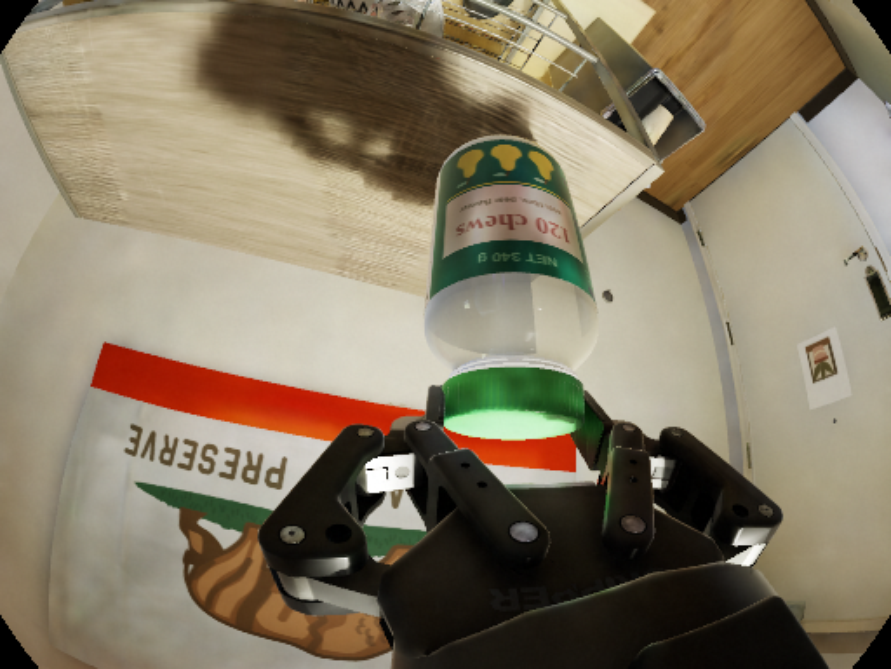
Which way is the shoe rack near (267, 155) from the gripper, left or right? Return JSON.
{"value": "left"}

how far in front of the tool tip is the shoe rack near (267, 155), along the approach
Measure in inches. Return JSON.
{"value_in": 5}

